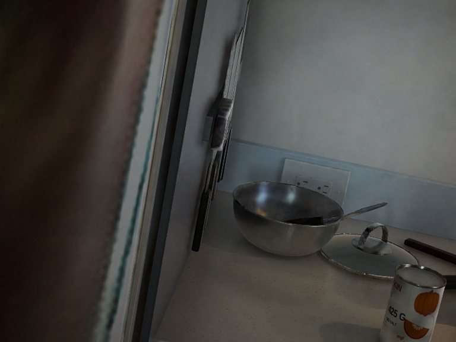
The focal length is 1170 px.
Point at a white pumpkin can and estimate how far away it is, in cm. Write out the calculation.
Pixel: (403, 306)
Endpoints: (388, 300), (438, 312)
Span in the image = √((438 - 388)² + (312 - 300)²) = 51 px
Physical span ≈ 7.3 cm
Distance from the camera = focal length · physical span / span in the image = 1170 · 7.3 / 51 = 167.5 cm
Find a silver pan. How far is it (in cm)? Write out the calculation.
Pixel: (265, 217)
Endpoints: (233, 209), (337, 229)
Span in the image = √((337 - 233)² + (229 - 209)²) = 106 px
Physical span ≈ 17.6 cm
Distance from the camera = focal length · physical span / span in the image = 1170 · 17.6 / 106 = 194.3 cm
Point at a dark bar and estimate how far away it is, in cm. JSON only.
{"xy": [433, 253], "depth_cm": 207.9}
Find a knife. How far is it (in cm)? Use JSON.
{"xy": [195, 243], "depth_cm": 182.9}
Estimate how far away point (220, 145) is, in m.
1.694
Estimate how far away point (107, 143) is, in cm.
130.3
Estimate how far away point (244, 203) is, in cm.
205.1
